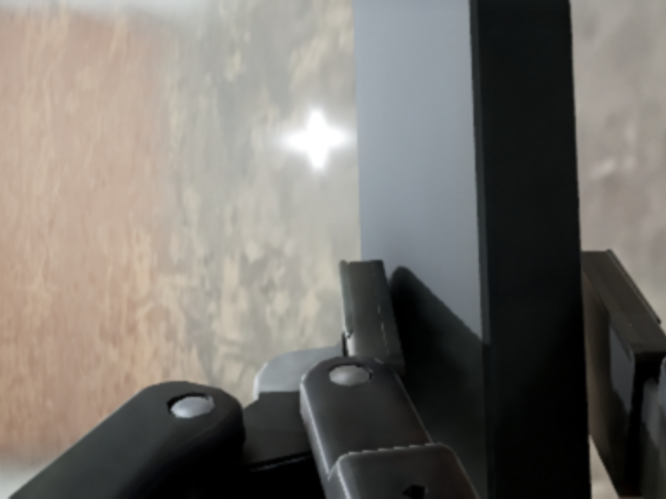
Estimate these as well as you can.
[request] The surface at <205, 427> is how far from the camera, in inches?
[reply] 4.5 inches
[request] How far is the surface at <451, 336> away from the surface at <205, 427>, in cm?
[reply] 5.0 centimetres
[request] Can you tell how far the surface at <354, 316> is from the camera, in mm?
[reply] 147 millimetres
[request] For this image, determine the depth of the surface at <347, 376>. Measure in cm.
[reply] 12.3 centimetres
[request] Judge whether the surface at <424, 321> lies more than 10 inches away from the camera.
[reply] Nope
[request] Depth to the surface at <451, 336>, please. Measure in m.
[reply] 0.153 metres
